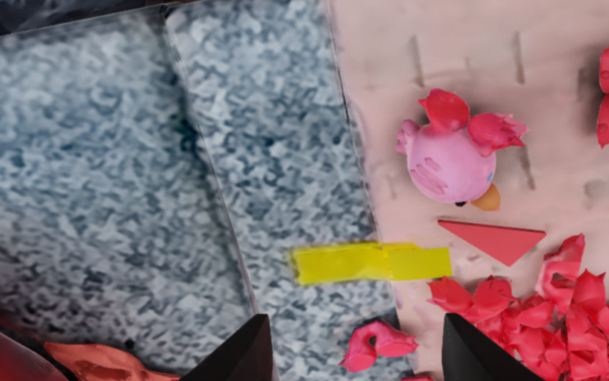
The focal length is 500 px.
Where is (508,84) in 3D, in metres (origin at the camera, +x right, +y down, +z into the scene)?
(0.070, -0.036, 0.168)

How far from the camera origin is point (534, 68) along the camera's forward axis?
0.544 ft

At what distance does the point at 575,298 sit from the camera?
0.196m

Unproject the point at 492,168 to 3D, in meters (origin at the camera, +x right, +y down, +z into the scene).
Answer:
(0.060, -0.007, 0.156)

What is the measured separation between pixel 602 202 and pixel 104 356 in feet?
0.722

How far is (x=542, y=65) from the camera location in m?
0.165

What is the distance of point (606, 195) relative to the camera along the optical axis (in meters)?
0.182

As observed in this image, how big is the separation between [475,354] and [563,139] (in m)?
0.119

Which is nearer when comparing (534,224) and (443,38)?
(443,38)

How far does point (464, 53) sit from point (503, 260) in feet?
0.272

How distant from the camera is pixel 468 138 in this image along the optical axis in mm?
152

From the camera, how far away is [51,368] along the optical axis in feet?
0.713

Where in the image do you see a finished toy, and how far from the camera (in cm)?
(464, 173), 15.3 cm

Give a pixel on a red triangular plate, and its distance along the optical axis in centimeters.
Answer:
[512, 238], 18.9 centimeters

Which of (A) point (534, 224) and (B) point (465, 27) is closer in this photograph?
(B) point (465, 27)

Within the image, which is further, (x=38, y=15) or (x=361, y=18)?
(x=38, y=15)

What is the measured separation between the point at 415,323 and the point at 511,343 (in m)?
0.039

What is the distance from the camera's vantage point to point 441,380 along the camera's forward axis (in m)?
0.224

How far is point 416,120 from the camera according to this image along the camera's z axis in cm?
17.6
